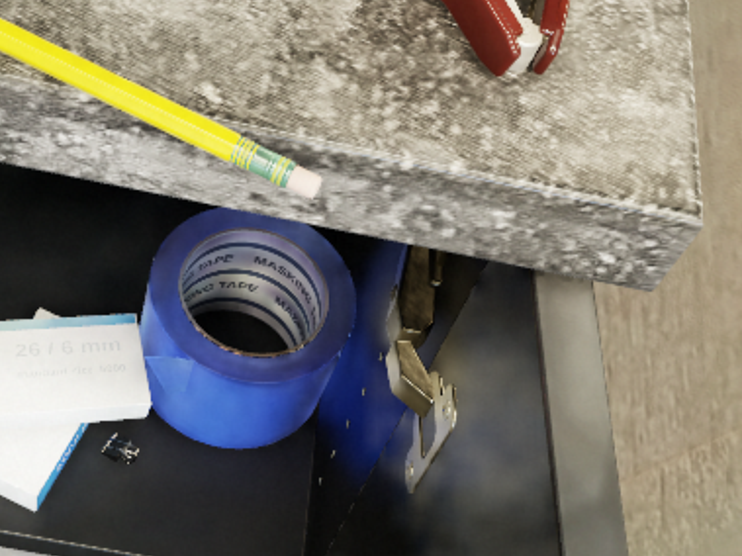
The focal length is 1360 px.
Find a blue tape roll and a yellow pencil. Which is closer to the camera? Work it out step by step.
Blue tape roll: pixel (192, 380), depth ~ 70.2 cm
Yellow pencil: pixel (198, 126), depth ~ 35.2 cm
Comparison: 35.2 < 70.2
Answer: yellow pencil
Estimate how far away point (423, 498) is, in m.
0.50
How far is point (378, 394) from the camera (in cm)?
61.1
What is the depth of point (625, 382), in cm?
140.8
